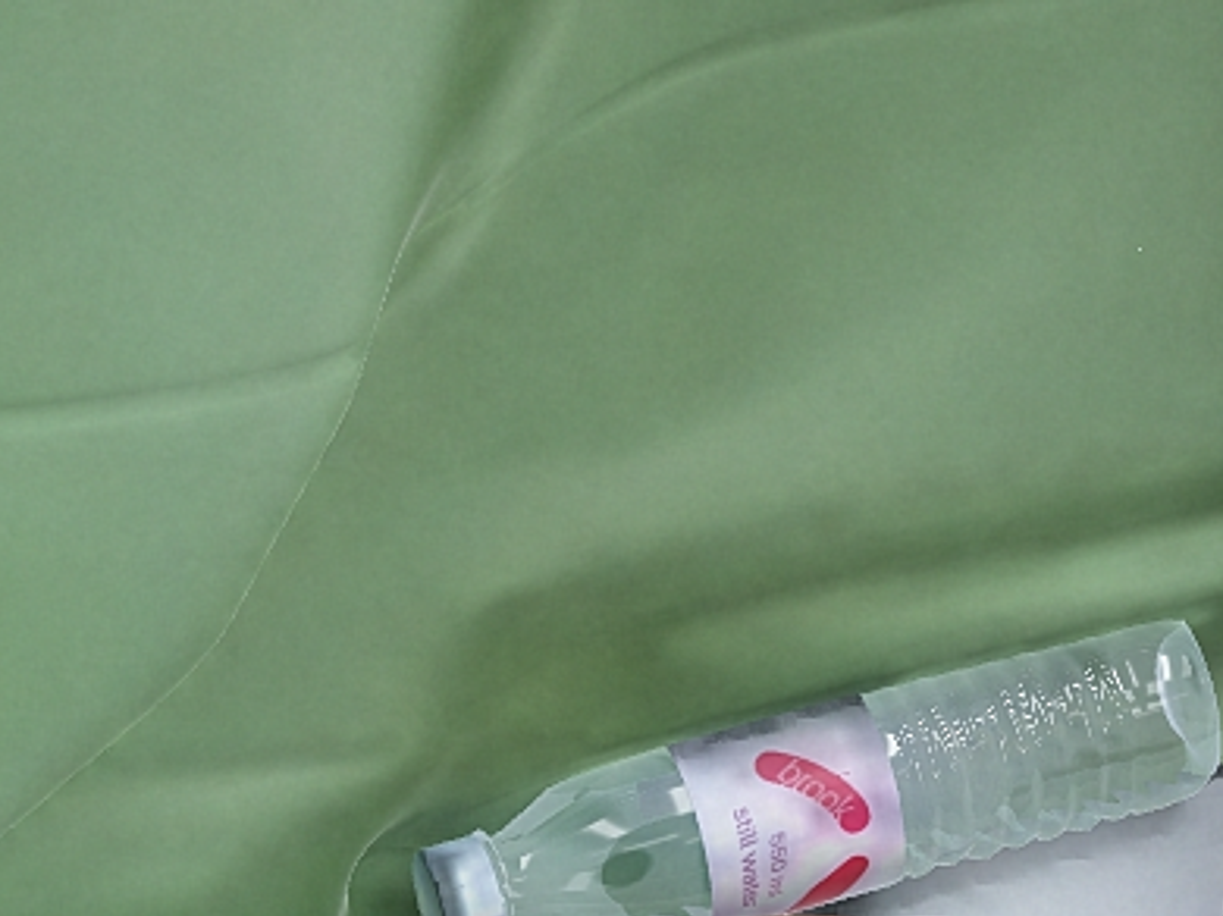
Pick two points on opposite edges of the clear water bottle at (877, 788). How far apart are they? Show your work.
True size ~ 20.8 cm
Edges: (498, 893), (1212, 696)
Size in the image = sqrt((1212 - 498)**2 + (893 - 696)**2) = 741 px
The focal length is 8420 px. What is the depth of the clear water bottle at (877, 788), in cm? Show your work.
Depth = focal length * true size / size in the image = 8420 * 20.8 / 741 = 236.4 cm
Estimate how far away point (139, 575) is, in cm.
212.4
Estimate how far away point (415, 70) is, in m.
2.08
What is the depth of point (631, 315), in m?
2.24
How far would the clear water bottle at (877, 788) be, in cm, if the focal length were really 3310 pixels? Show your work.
Depth = focal length * true size / size in the image = 3310 * 20.8 / 741 = 92.9 cm
